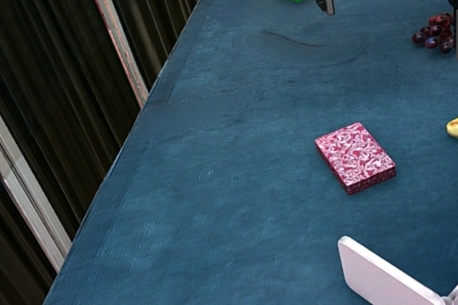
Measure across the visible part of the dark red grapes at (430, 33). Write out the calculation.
Real size ≈ 5.3 cm
Opposite edges: (413, 34), (452, 32)
Size in the image = √((452 − 413)² + (34 − 32)²) = 39 px
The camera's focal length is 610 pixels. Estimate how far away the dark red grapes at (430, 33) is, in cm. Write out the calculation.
Distance from the camera = focal length × real size ÷ size in the image = 610 × 5.3 ÷ 39 = 82.9 cm
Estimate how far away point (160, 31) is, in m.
1.623
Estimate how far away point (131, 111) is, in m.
1.551
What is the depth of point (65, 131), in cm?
125.6
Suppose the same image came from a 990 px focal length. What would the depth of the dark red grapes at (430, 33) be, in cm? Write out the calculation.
Distance from the camera = focal length × real size ÷ size in the image = 990 × 5.3 ÷ 39 = 134.5 cm
